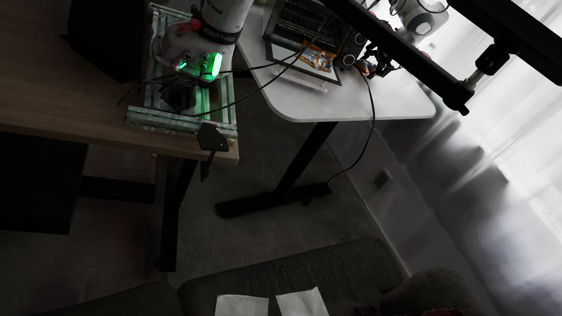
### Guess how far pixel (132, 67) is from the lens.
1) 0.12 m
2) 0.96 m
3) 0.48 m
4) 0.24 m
2)

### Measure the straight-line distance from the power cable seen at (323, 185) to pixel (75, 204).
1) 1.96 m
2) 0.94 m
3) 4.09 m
2)

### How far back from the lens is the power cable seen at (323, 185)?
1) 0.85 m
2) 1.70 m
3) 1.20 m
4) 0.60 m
2)

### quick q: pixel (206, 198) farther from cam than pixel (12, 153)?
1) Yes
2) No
1)

